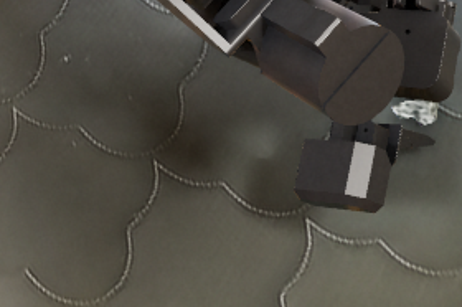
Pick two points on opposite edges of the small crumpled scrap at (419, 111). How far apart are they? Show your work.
Physical size ≈ 3.2 cm
Opposite edges: (392, 107), (437, 115)
Size in the image = √((437 - 392)² + (115 - 107)²) = 46 px
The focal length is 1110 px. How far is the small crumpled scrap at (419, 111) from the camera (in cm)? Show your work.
Distance from the camera = focal length × physical size / size in the image = 1110 × 3.2 / 46 = 77.2 cm
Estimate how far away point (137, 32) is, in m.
0.84
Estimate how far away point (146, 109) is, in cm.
82.6
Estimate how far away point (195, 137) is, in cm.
81.6
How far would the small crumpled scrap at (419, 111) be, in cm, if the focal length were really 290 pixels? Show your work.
Distance from the camera = focal length × physical size / size in the image = 290 × 3.2 / 46 = 20.2 cm
